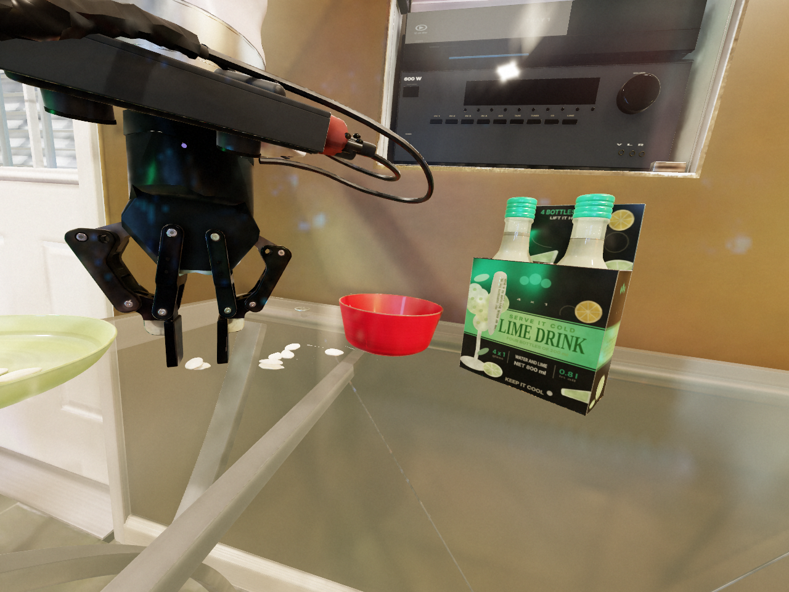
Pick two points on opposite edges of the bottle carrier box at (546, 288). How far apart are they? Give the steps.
Actual size ≈ 17.5 cm
Opposite edges: (523, 391), (566, 204)
Size in the image = sqrt((566 - 523)^2 + (391 - 204)^2) = 192 px
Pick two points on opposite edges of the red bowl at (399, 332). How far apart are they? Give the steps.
Actual size ≈ 10.0 cm
Opposite edges: (342, 320), (435, 329)
Size in the image = sqrt((435 - 342)^2 + (329 - 320)^2) = 93 px
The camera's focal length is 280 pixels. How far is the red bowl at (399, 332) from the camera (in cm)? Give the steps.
Depth = focal length * actual size / size in the image = 280 * 10.0 / 93 = 30.1 cm
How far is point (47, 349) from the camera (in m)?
0.227
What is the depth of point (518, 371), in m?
0.243
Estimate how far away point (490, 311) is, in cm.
25.7
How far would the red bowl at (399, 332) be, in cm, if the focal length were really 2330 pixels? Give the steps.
Depth = focal length * actual size / size in the image = 2330 * 10.0 / 93 = 250.5 cm
